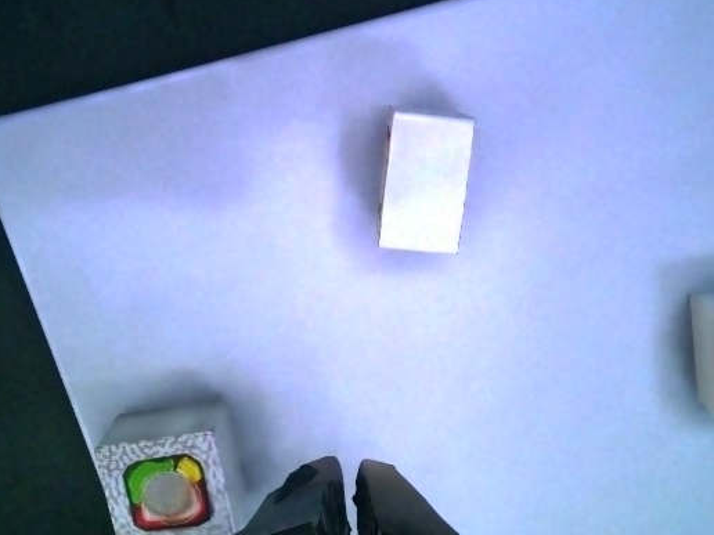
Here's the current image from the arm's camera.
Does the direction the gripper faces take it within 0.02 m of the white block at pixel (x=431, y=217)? No.
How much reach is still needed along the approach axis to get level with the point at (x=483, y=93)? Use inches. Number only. 3.6
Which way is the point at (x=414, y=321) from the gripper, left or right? right
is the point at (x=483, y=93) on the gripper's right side Yes.
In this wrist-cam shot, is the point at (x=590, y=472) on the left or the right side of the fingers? right
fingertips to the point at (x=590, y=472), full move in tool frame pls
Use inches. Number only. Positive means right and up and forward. (3.1, -2.1, 3.5)
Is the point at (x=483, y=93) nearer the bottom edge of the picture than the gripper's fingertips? No.
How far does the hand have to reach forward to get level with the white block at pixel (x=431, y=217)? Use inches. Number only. 2.1
